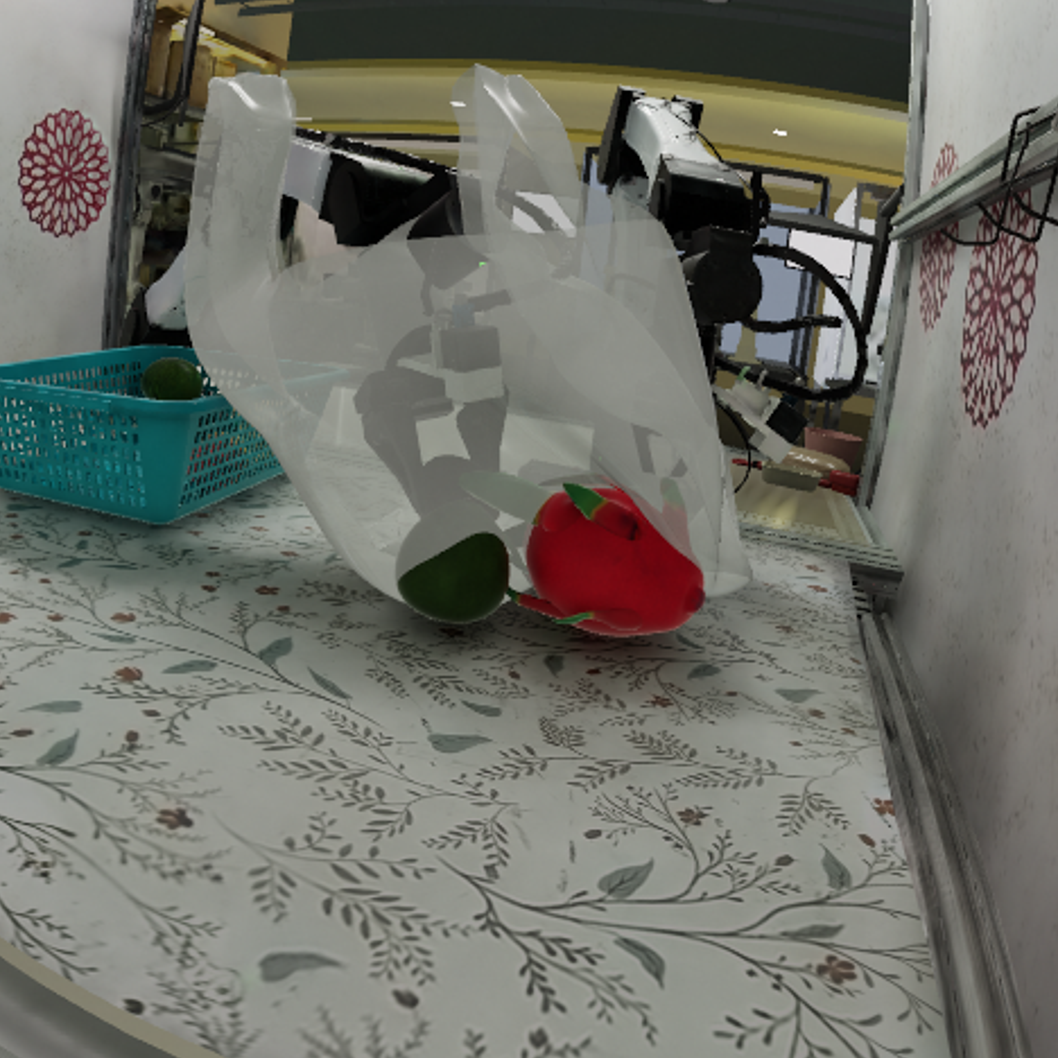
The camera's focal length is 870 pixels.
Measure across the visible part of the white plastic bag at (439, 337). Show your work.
True size ≈ 27.8 cm
Endpoints: (194, 349), (695, 325)
Size in the image = √((695 - 194)² + (349 - 325)²) = 502 px
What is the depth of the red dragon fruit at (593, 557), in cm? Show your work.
True size ≈ 11.6 cm
Endpoints: (531, 534), (705, 599)
Size in the image = √((705 - 531)² + (599 - 534)²) = 186 px
Depth = focal length × true size / size in the image = 870 × 11.6 / 186 = 54.3 cm
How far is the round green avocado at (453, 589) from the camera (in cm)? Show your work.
True size ≈ 6.5 cm
Endpoints: (416, 610), (508, 559)
Size in the image = √((508 - 416)² + (610 - 559)²) = 105 px
Depth = focal length × true size / size in the image = 870 × 6.5 / 105 = 53.9 cm
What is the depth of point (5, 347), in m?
1.23
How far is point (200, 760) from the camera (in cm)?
36.4
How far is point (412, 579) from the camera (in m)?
0.52
